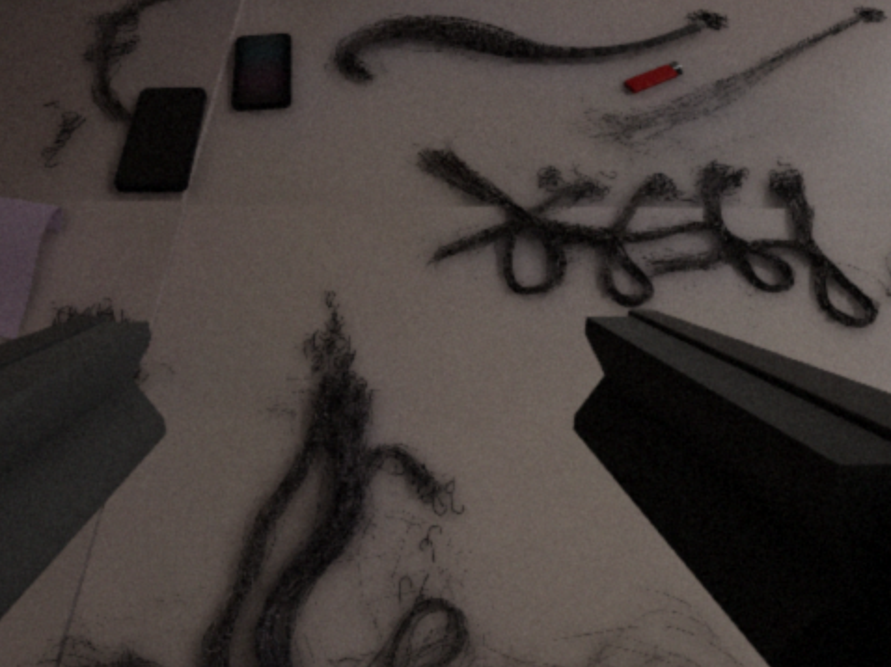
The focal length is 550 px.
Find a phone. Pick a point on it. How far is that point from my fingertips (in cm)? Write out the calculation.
Where the fingertips would meet: pixel (369, 358), depth ≈ 10.9 cm
Phone: pixel (254, 75), depth ≈ 67.5 cm
Forward = object depth - fingertip depth = 67.5 - 10.9 = 56.6 cm
Right of the fingertips ≈ -15.4 cm
Down from the fingertips ≈ -38.7 cm
Straight-line distance = √(forward² + right² + down²) = √(56.6² + (-15.4)² + (-38.7)²) = 70.3 cm
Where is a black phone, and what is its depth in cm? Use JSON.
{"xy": [148, 142], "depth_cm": 61.5}
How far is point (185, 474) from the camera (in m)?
0.45
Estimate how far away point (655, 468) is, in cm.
7.5
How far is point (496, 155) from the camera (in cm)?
61.9
